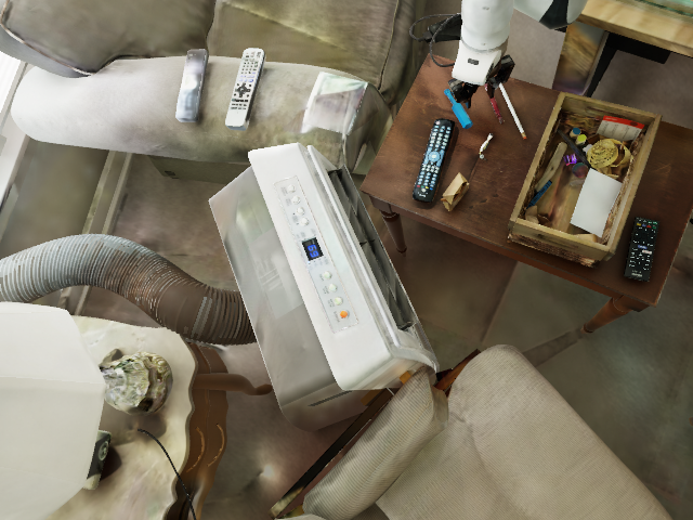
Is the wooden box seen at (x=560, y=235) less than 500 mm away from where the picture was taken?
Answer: Nope
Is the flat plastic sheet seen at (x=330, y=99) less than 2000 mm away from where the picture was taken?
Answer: Yep
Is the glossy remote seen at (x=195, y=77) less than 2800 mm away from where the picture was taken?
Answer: Yep
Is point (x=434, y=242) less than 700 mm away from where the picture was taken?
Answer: Nope
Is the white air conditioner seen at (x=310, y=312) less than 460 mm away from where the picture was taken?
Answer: Nope
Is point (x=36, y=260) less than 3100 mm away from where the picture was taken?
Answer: Yep
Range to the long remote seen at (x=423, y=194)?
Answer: About 1175 mm
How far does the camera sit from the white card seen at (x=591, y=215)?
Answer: About 1091 mm
